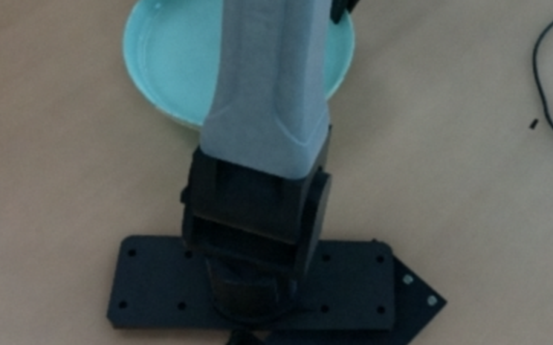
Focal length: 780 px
The camera sees the spot at (x=320, y=228) at a depth of 507 millimeters.
When the spot at (x=222, y=295) and the spot at (x=332, y=144) are compared by distance to the camera, the closer is the spot at (x=222, y=295).
The scene depth at the spot at (x=14, y=14) is 736 millimeters.
The photo places the spot at (x=489, y=176) at a depth of 635 millimeters.
The depth of the spot at (x=249, y=48) is 400 millimeters.
From the viewpoint of this photo, the spot at (x=38, y=324) is 576 millimeters away.
Straight-line distance, the spot at (x=489, y=176) to the spot at (x=14, y=14): 446 millimeters.
The distance from the spot at (x=320, y=228) to the spot at (x=332, y=144) is 160 millimeters.
